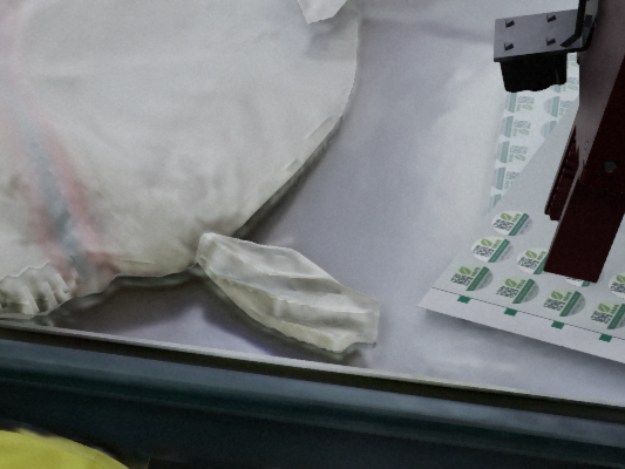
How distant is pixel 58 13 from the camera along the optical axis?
1276 mm

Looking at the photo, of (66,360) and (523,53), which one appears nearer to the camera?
(66,360)

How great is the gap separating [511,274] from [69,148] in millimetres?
196

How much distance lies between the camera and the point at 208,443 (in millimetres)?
860

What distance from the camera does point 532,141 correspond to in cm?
119.7

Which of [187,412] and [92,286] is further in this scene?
[92,286]

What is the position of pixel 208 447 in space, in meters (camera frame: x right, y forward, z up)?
(-0.036, 0.861, -0.073)

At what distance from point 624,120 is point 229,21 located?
1.443ft

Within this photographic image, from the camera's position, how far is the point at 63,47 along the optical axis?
125.2 cm

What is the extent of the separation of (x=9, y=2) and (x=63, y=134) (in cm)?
21.1

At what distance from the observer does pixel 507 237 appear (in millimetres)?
1111

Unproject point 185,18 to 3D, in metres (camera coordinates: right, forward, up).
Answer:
(-0.065, 1.291, 0.111)

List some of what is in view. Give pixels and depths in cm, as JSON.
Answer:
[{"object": "crumpled pale cloth", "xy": [323, 306], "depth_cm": 102.8}, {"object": "oval green sticker", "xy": [495, 255], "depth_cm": 109.6}]

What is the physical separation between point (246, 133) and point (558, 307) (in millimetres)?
197

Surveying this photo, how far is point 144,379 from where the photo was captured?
84.0 centimetres

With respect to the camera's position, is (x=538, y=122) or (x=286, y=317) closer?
(x=286, y=317)

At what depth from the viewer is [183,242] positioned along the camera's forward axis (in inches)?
41.72

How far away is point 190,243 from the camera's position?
106.2 centimetres
